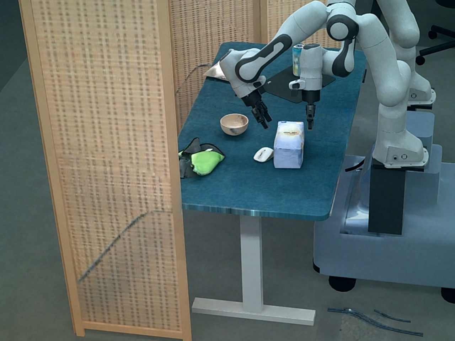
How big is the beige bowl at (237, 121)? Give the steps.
Physical size ≈ 11.3 cm
Edges: (220, 124), (247, 124)
Size in pixels = 247 − 220 = 27 px
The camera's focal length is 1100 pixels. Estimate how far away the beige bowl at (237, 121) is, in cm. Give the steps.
Depth = focal length × physical size / size in pixels = 1100 × 11.3 / 27 = 460.4 cm
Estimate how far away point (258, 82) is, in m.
4.371
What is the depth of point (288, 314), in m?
4.743
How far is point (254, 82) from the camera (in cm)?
437.3
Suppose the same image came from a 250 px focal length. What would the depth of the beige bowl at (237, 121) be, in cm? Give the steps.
Depth = focal length × physical size / size in pixels = 250 × 11.3 / 27 = 104.6 cm
